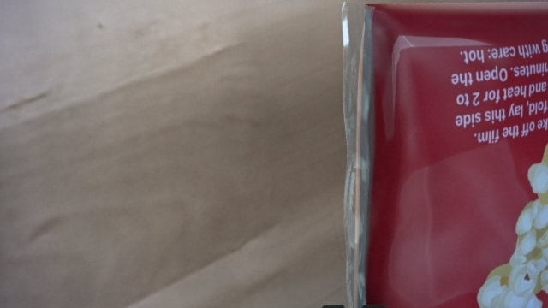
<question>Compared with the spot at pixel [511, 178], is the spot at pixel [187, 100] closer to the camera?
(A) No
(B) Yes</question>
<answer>(A) No</answer>
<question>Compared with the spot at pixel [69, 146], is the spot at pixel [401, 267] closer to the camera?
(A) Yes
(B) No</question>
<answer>(A) Yes</answer>
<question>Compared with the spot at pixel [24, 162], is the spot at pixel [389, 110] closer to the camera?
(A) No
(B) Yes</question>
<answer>(B) Yes</answer>
